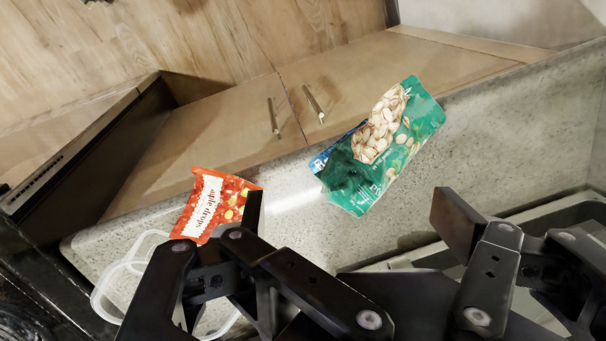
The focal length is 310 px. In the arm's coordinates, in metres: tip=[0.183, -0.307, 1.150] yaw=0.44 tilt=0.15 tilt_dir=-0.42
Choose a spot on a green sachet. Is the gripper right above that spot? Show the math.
Green sachet: at (361, 185)
Going straight down, the gripper lands at: (262, 27)
Error right in the picture ~ 0.086 m
Error up in the picture ~ -0.120 m
Picture right, in the arm's axes = (cos(yaw), sin(yaw)) = (cos(0.44), sin(0.44)) = (0.905, 0.426)
Picture up, in the arm's axes = (-sin(yaw), cos(yaw)) = (-0.426, 0.905)
Move = error right * picture right + error up * picture up = 0.086 * (0.905, 0.426) + (-0.120) * (-0.426, 0.905) = (0.129, -0.072) m
Goal = tip + move = (0.183, -0.307) + (0.129, -0.072) = (0.312, -0.379) m
Length of the move = sqrt(0.129**2 + (-0.072)**2) = 0.148 m
Lined up (within 0.02 m)? 0.148 >= 0.02, so no
